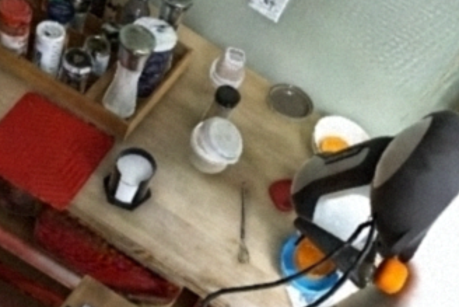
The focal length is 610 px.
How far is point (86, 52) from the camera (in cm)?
112.3
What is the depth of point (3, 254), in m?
1.724
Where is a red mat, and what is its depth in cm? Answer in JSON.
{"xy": [52, 140], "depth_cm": 110.0}
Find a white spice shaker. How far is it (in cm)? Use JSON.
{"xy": [49, 48], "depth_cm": 109.1}
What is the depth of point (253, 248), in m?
1.138
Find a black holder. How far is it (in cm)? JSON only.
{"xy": [144, 191], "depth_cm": 107.0}
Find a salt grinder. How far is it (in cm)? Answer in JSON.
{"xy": [123, 98], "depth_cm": 114.1}
